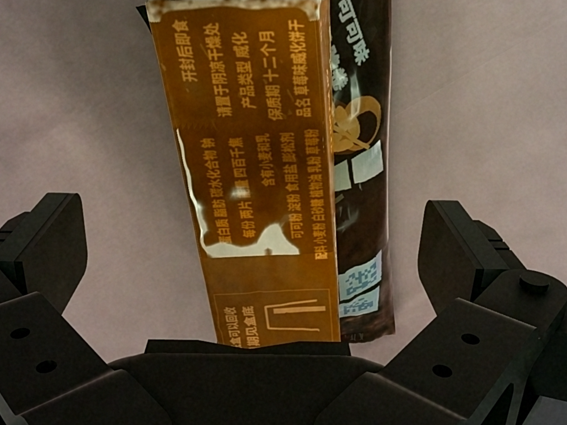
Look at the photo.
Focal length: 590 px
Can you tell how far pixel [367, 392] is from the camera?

The camera is 6.8 cm from pixel [367, 392].

